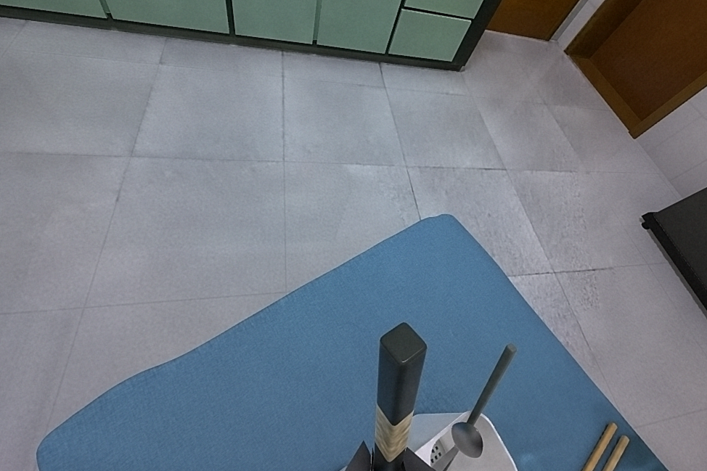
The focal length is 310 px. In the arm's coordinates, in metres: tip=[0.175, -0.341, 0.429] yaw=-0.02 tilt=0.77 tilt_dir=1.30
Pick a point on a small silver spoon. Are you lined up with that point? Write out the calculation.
Small silver spoon: at (461, 435)
Going straight down, the gripper lands at: (302, 415)
Gap right in the picture ≈ 0.128 m
Gap up in the picture ≈ -0.012 m
Picture right, in the arm's axes = (cos(yaw), sin(yaw)) = (cos(-0.02), sin(-0.02)) = (1.000, -0.020)
Picture up, in the arm's axes = (-sin(yaw), cos(yaw)) = (0.020, 1.000)
Move = gap right × picture right + gap up × picture up = 0.128 × (1.000, -0.020) + (-0.012) × (0.020, 1.000) = (0.128, -0.015) m
Goal = tip + move = (0.175, -0.341) + (0.128, -0.015) = (0.303, -0.356) m
Distance to move = √(0.128² + (-0.015)²) = 0.129 m
Lined up (within 0.02 m)? 0.129 ≥ 0.02, so no
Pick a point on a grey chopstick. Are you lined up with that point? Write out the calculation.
Grey chopstick: at (475, 412)
Going straight down, the gripper lands at: (302, 415)
Gap right in the picture ≈ 0.146 m
Gap up in the picture ≈ 0.004 m
Picture right, in the arm's axes = (cos(yaw), sin(yaw)) = (cos(-0.02), sin(-0.02)) = (1.000, -0.020)
Picture up, in the arm's axes = (-sin(yaw), cos(yaw)) = (0.020, 1.000)
Move = gap right × picture right + gap up × picture up = 0.146 × (1.000, -0.020) + 0.004 × (0.020, 1.000) = (0.146, 0.001) m
Goal = tip + move = (0.175, -0.341) + (0.146, 0.001) = (0.321, -0.340) m
Distance to move = √(0.146² + 0.001²) = 0.146 m
Lined up (within 0.02 m)? 0.146 ≥ 0.02, so no
